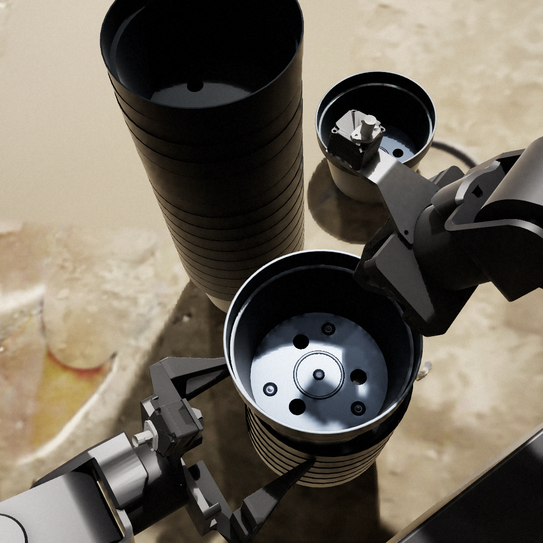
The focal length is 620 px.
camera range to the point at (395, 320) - 0.483 meters
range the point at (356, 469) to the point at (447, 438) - 0.180 meters
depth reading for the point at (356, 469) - 0.547 meters
